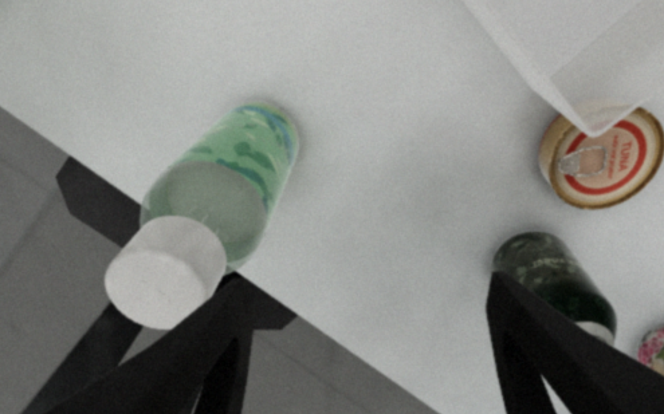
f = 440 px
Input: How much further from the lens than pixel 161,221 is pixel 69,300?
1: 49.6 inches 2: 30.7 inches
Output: 1: 49.6 inches
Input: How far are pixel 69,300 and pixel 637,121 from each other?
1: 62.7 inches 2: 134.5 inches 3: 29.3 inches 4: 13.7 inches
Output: 1: 62.7 inches
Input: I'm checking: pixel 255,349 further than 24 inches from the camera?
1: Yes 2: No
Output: 1: Yes
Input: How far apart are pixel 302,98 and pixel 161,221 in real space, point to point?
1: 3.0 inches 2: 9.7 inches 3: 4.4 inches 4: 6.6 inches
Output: 4: 6.6 inches
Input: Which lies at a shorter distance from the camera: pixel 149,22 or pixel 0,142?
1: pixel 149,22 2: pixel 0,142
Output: 1: pixel 149,22
